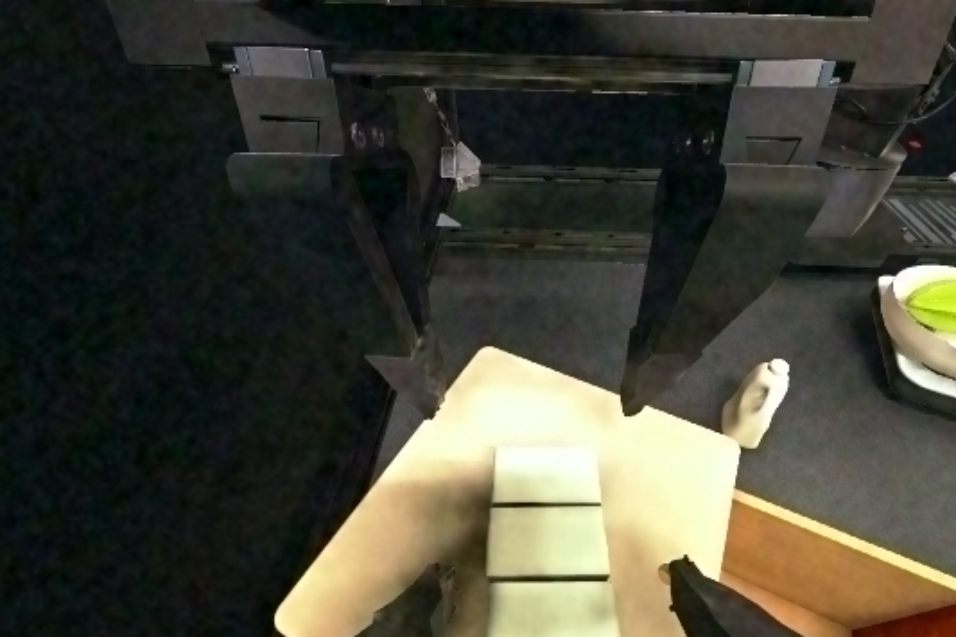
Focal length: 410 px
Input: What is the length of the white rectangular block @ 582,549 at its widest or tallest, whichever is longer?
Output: Around 3.7 cm
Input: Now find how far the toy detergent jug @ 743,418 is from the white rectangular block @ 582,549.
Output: Around 21.7 cm
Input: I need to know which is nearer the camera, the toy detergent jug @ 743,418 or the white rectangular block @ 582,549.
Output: The white rectangular block
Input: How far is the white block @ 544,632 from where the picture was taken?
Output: Around 11.1 cm
